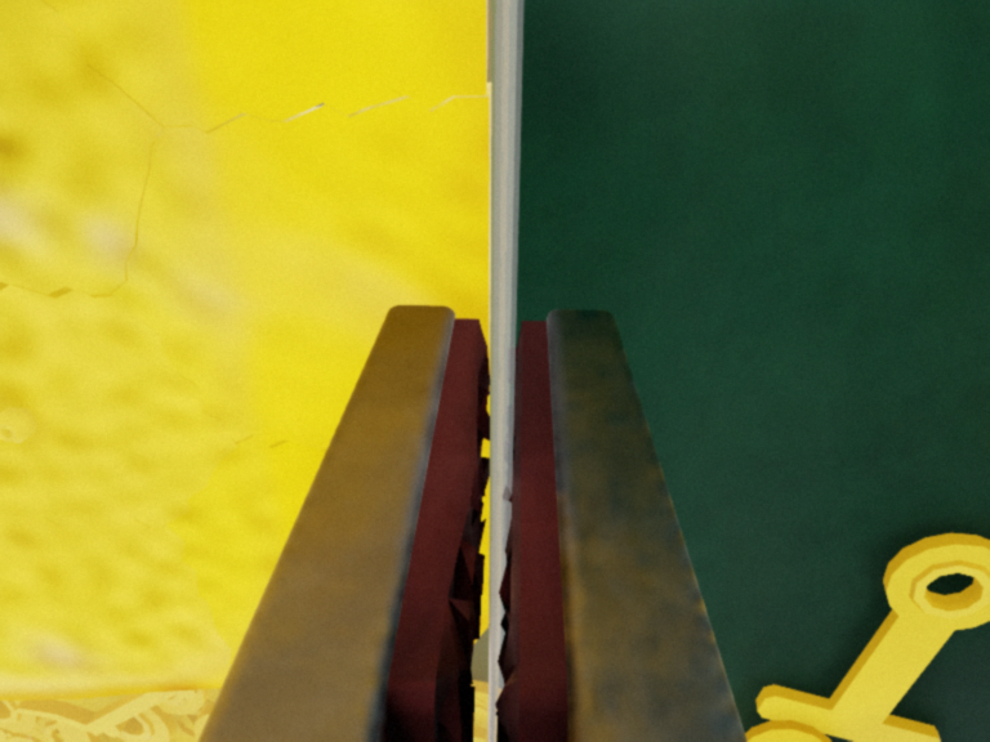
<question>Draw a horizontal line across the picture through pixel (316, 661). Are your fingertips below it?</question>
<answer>no</answer>
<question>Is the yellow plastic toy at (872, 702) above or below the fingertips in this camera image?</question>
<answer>below</answer>
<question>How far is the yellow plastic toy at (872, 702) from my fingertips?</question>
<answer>12.6 centimetres</answer>
